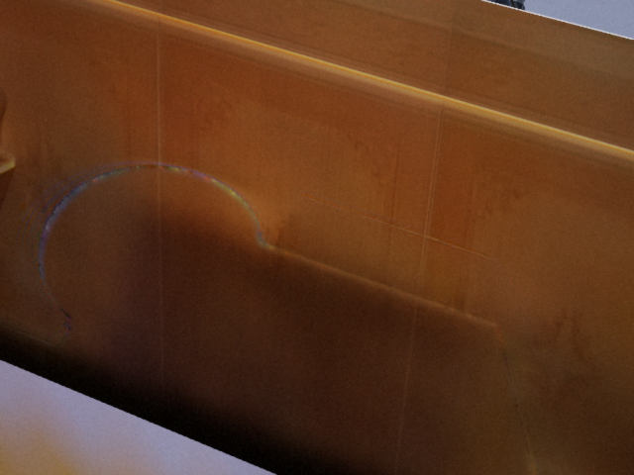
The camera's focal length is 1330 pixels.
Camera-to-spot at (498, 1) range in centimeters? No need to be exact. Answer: From the lens, the spot at (498, 1) is about 242 cm away.
